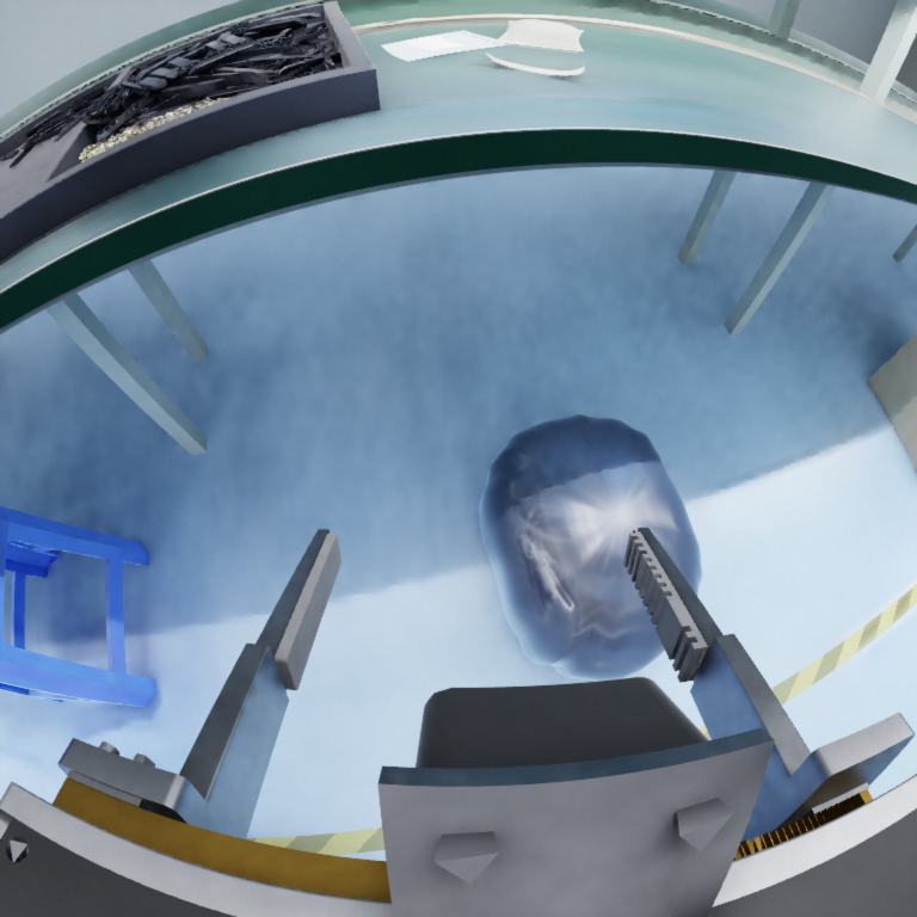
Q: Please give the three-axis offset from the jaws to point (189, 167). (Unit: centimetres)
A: left by 17.9 centimeters, up by 16.5 centimeters, forward by 15.5 centimeters
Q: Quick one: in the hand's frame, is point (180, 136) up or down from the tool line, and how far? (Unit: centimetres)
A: up by 18.4 centimeters
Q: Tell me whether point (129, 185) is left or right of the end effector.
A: left
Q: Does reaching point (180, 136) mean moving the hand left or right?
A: left
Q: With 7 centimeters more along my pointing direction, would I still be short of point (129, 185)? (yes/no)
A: yes
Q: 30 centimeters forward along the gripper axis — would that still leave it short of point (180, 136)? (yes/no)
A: no
